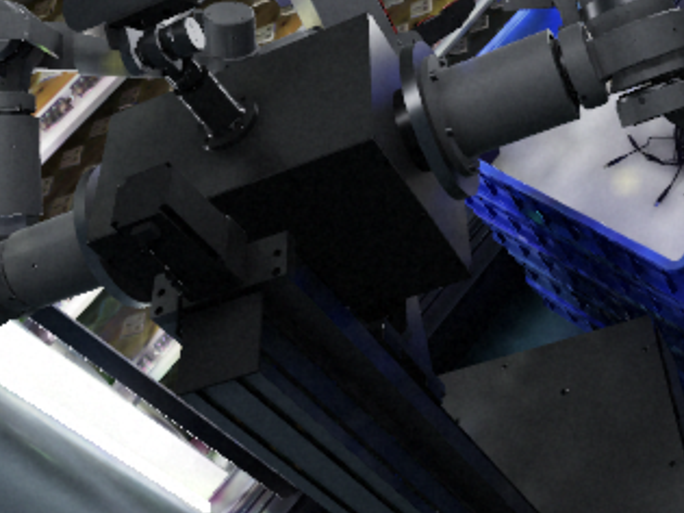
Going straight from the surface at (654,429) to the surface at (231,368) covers 2.9 feet.
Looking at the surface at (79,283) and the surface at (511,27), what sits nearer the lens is the surface at (79,283).
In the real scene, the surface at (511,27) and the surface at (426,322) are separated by 2.0 feet, point to point.
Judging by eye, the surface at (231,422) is 3.0 feet from the camera.
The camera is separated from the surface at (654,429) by 5.0 feet.
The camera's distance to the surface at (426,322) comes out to 6.8 feet.
